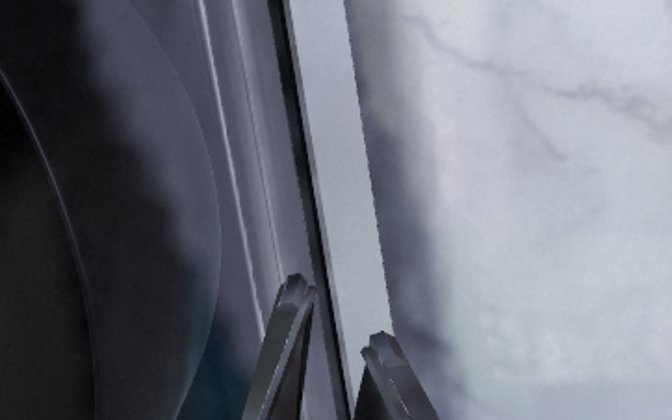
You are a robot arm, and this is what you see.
From pixel (491, 365), how far is pixel (641, 231)? I need it in cm. Number only. 5.4
Is pixel (641, 231) nearer than 14 cm to the camera or not? Yes or no? no
Please tell me the depth of pixel (661, 129) as seen from the camera. I need it in cm. Number only. 26.4
What's the range from the camera to pixel (387, 84)? I need it in cm. Number only. 29.7
the depth at pixel (288, 65)? I need it in cm. Number only. 24.6
How far does pixel (515, 203) lie from the point of view of this shot? I need it in cm. Number only. 28.8
What's the depth to pixel (491, 365)? I need it in cm. Number only. 30.5
